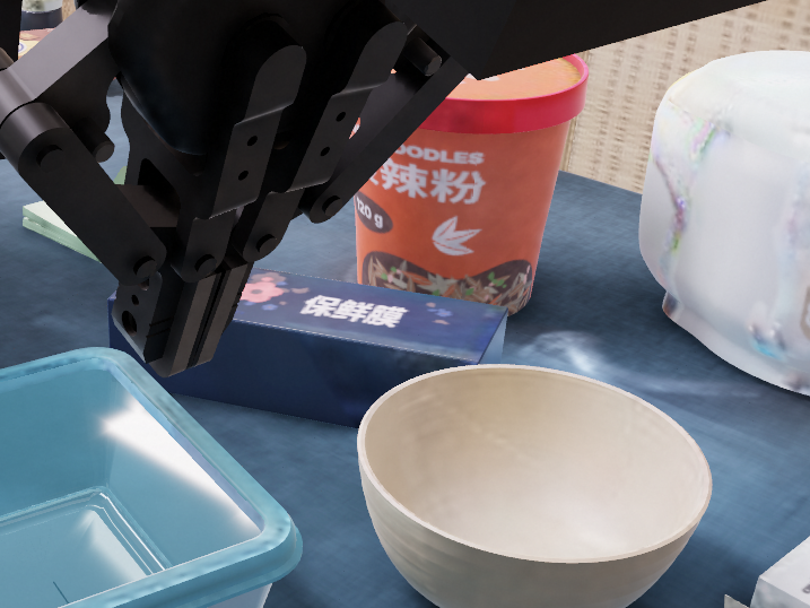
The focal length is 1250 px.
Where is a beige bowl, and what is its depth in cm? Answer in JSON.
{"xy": [501, 511], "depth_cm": 46.9}
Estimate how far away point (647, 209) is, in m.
0.605
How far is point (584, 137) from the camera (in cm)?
145.5
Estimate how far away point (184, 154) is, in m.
0.256
